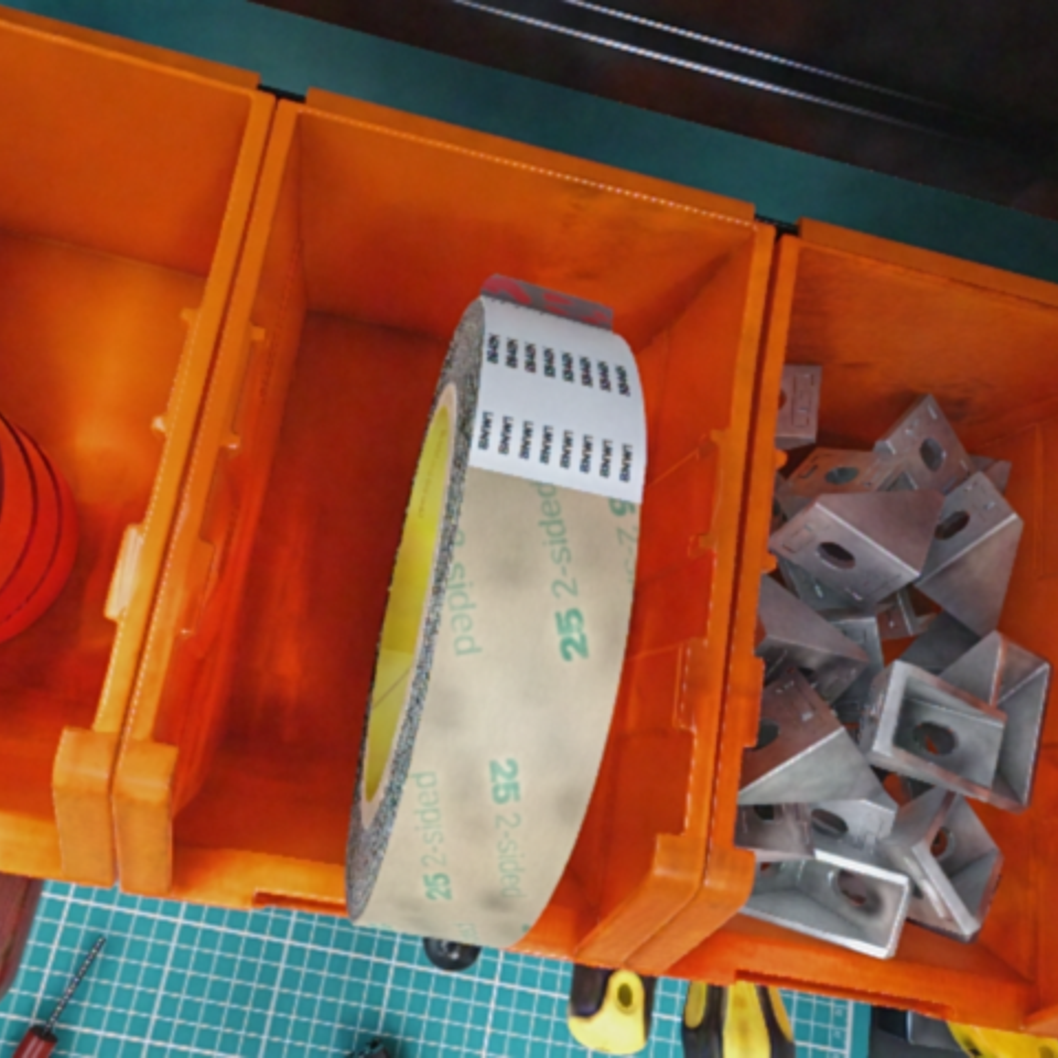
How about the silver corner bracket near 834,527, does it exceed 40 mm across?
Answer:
No.
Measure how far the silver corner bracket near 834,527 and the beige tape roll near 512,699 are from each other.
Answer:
Around 120 mm.
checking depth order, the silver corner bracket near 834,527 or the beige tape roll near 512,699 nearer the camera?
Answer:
The beige tape roll.
